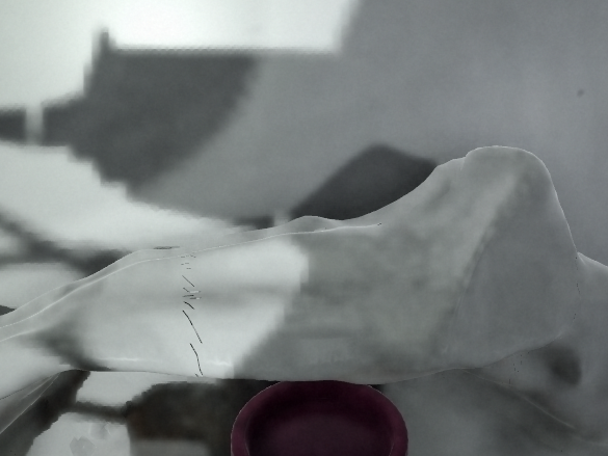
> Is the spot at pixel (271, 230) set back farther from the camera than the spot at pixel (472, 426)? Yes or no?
no
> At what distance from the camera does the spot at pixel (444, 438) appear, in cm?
17.7 cm
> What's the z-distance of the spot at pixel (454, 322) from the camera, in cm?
9.9 cm
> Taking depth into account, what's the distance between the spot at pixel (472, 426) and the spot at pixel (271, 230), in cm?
9.9 cm
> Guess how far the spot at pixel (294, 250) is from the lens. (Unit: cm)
13.3 cm
